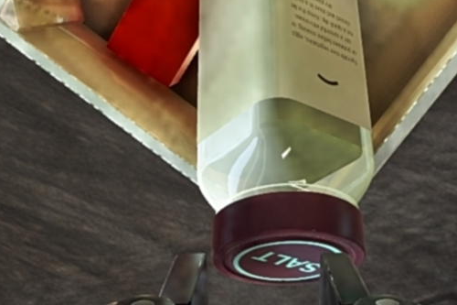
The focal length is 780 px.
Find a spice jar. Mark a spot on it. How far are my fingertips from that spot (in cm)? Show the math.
Where the fingertips would meet: pixel (261, 295), depth ≈ 17.6 cm
Spice jar: pixel (274, 86), depth ≈ 21.7 cm
Forward = object depth − fingertip depth = 21.7 − 17.6 = 4.1 cm
Right of the fingertips ≈ 0.4 cm
Down from the fingertips ≈ -5.0 cm
Distance = √(forward² + right² + down²) = √(4.1² + 0.4² + (-5.0)²) = 6.5 cm
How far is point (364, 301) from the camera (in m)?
0.131
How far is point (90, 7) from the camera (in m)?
0.304
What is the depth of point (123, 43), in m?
0.289
